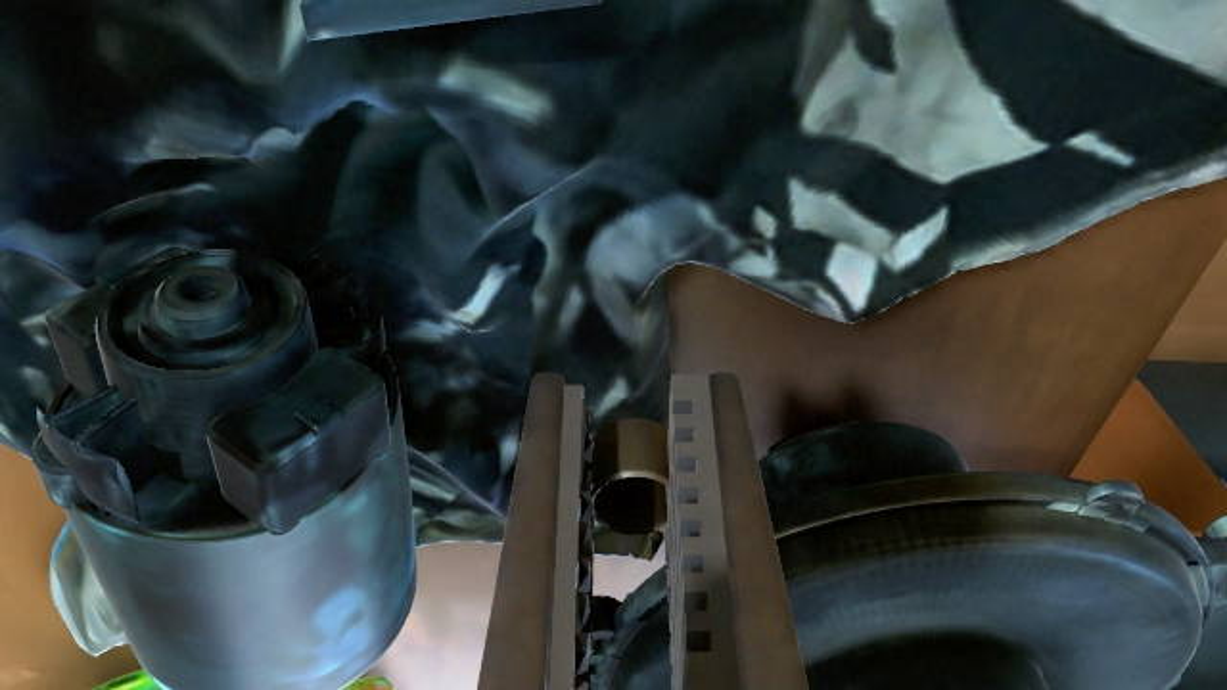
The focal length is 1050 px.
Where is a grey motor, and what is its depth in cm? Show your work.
Position in the image: (192, 535)
Endpoints: (34, 468), (408, 468)
Size in the image = 408 - 34 = 374 px
True size: about 6.7 cm
Distance from the camera = focal length * true size / size in the image = 1050 * 6.7 / 374 = 18.8 cm
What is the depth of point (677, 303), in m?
0.264
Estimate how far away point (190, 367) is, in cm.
18.4
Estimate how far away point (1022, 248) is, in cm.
23.7
